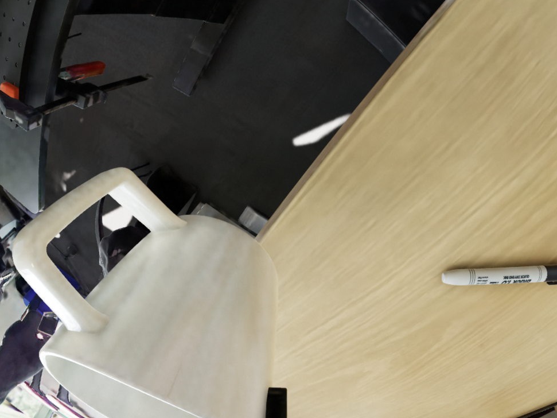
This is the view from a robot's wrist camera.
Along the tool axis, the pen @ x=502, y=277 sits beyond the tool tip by 0.07 m.
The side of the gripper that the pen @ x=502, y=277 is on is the right.
